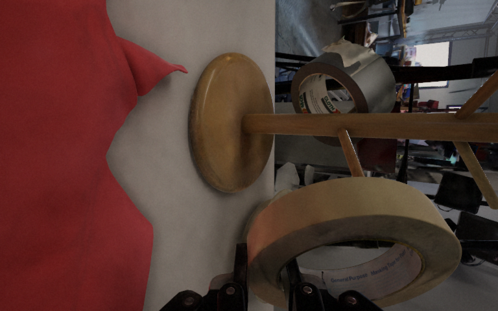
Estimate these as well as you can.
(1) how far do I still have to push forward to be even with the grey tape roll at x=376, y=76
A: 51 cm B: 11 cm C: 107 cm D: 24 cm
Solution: B
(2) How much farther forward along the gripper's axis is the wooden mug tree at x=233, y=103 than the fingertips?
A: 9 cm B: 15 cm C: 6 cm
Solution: B
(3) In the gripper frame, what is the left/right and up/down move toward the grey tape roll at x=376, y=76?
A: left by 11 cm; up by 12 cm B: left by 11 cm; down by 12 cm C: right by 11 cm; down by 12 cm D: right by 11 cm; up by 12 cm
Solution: D
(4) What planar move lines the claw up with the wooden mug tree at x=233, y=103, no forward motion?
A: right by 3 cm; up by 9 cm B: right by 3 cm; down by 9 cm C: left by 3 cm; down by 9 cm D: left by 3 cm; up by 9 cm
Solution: D
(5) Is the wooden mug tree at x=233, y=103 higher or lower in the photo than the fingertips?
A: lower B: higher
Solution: B
